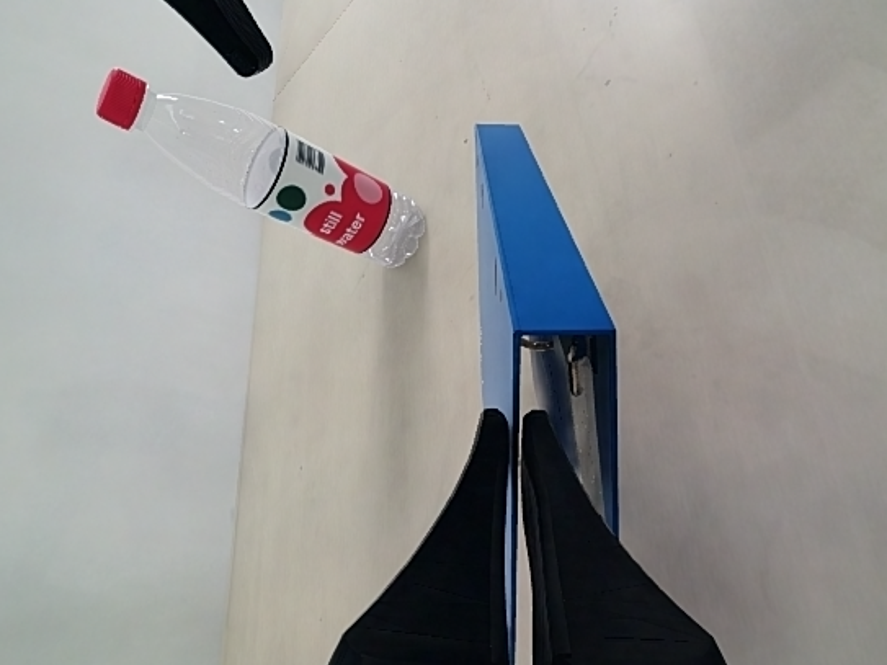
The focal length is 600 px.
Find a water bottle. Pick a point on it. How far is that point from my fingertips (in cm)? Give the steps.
Where the fingertips would meet: pixel (516, 439), depth ~ 14.2 cm
Water bottle: pixel (193, 124), depth ~ 37.3 cm
Forward = object depth - fingertip depth = 37.3 - 14.2 = 23.1 cm
Right of the fingertips ~ -19.7 cm
Down from the fingertips ~ -16.5 cm
Total distance = sqrt(forward**2 + right**2 + down**2) = sqrt(23.1**2 + (-19.7)**2 + (-16.5)**2) = 34.6 cm
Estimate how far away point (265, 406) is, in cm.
62.8
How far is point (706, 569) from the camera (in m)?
0.268
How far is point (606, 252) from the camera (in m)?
0.354
